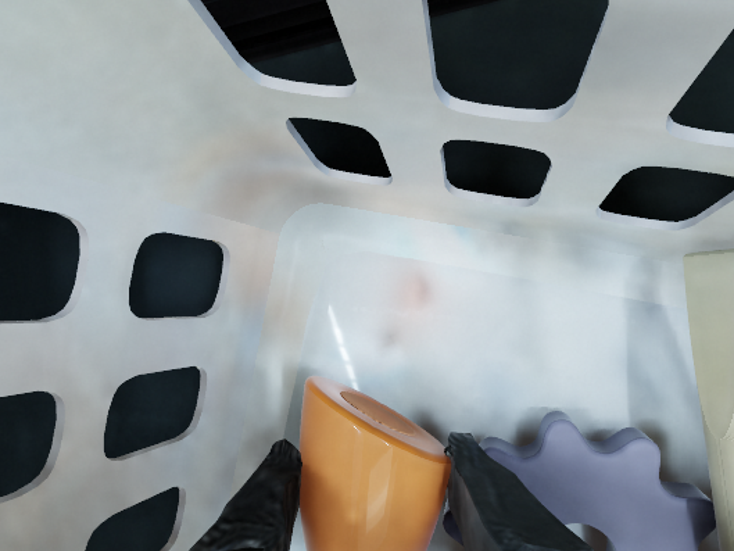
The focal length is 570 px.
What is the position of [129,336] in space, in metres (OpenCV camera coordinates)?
(-0.040, 0.010, 0.094)

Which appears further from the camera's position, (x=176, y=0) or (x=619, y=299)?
(x=619, y=299)

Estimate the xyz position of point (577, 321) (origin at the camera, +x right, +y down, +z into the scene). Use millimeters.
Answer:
(44, 10, 121)

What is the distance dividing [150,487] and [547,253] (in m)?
0.092

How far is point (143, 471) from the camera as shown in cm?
10.3

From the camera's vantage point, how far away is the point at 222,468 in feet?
0.424

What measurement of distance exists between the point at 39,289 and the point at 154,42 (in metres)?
0.112

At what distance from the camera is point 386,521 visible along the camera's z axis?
98 millimetres

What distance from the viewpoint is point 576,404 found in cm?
12.0

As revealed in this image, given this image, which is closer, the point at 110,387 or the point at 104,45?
the point at 104,45

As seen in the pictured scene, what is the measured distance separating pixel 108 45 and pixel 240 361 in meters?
0.077

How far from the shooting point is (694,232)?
9.9 centimetres

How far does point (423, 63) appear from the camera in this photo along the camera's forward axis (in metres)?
0.063

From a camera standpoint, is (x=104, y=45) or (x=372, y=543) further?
(x=372, y=543)

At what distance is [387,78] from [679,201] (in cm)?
8.5

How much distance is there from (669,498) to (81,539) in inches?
4.10

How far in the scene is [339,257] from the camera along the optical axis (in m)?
0.132

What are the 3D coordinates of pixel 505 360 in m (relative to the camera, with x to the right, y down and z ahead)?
(0.030, 0.018, 0.123)

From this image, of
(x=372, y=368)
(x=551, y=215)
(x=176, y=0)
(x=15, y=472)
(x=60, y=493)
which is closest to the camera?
(x=176, y=0)

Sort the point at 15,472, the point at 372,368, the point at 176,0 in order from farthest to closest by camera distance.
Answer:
the point at 15,472, the point at 372,368, the point at 176,0

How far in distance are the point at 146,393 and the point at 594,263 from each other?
11.4cm

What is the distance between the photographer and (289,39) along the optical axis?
5.35 inches

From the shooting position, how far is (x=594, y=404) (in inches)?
4.70
